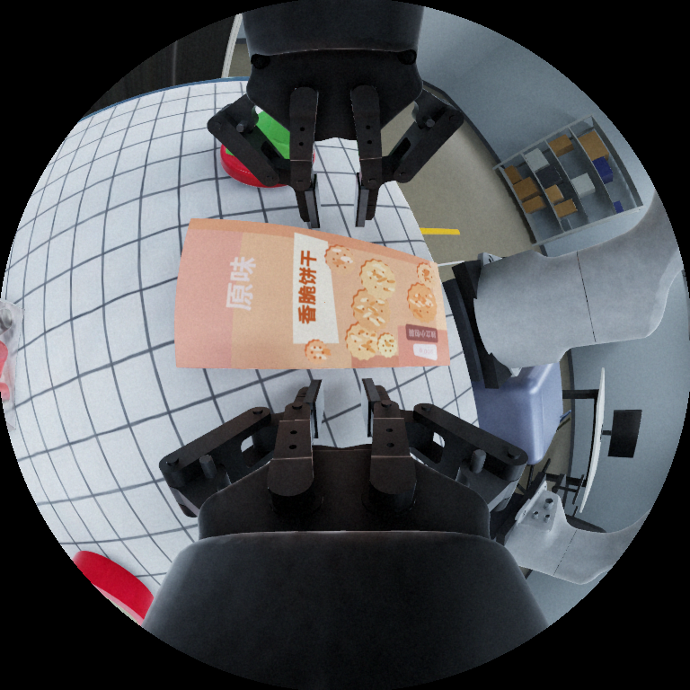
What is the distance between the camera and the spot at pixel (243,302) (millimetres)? 128 mm.
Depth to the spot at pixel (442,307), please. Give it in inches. 8 in.
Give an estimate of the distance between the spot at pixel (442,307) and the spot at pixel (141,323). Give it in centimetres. 25 cm.
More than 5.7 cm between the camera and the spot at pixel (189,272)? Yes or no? Yes.
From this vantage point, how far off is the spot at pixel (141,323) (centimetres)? 13 cm.
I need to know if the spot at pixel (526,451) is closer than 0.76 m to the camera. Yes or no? Yes.
